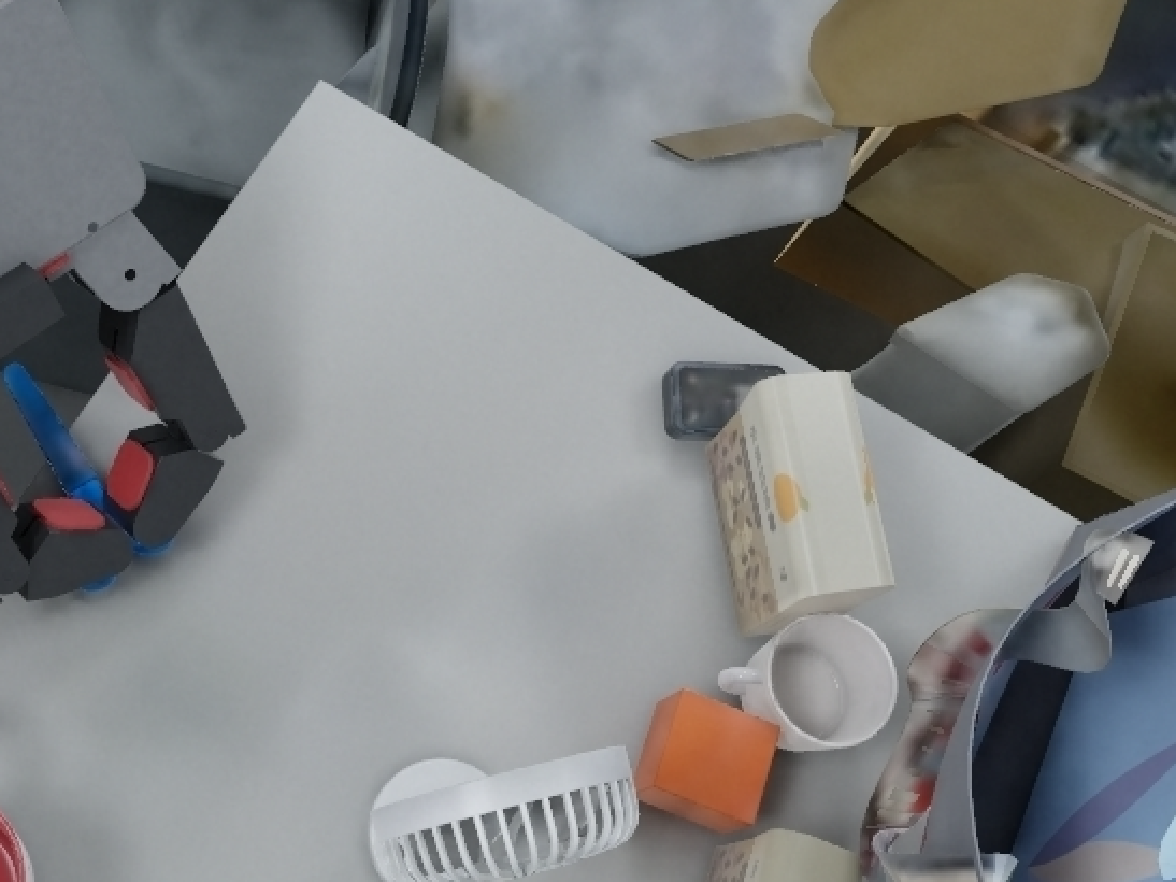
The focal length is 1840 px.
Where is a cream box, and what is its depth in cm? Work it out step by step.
Pixel: (828, 510)
Edge pixels: (768, 378), (818, 612)
Span in the image = sqrt((818 - 768)**2 + (612 - 378)**2) = 239 px
Actual span ~ 11.5 cm
Distance = focal length * actual span / span in the image = 1840 * 11.5 / 239 = 88.5 cm
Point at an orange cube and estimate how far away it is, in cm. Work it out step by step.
Pixel: (697, 771)
Edge pixels: (645, 741), (764, 781)
Span in the image = sqrt((764 - 645)**2 + (781 - 741)**2) = 126 px
Actual span ~ 6.5 cm
Distance = focal length * actual span / span in the image = 1840 * 6.5 / 126 = 94.9 cm
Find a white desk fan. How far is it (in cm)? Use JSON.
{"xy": [446, 850], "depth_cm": 73.1}
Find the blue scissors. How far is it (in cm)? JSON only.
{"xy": [54, 446], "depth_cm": 94.0}
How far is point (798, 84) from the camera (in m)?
1.43
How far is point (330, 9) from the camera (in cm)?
147.9
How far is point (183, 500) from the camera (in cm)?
89.9
